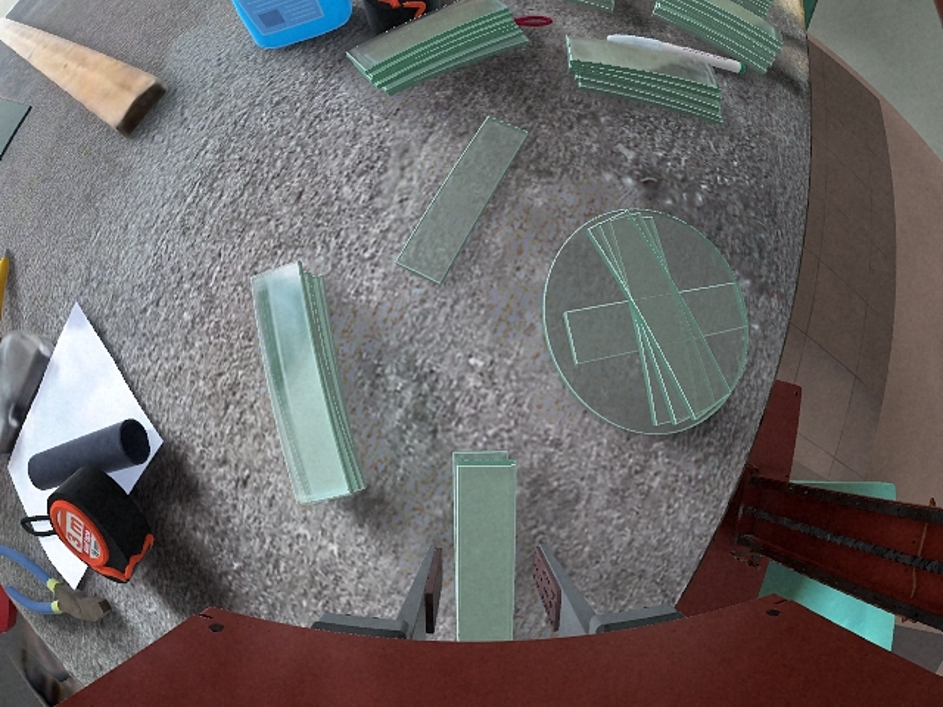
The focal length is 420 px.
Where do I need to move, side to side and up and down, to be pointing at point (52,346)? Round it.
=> Left by 37 cm and up by 11 cm
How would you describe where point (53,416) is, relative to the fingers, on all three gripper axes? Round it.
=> Left by 36 cm, up by 6 cm and forward by 3 cm
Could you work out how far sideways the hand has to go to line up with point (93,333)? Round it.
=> Left by 30 cm
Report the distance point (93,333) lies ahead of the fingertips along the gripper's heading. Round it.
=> 2 cm
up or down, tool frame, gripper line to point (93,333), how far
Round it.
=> Up by 12 cm
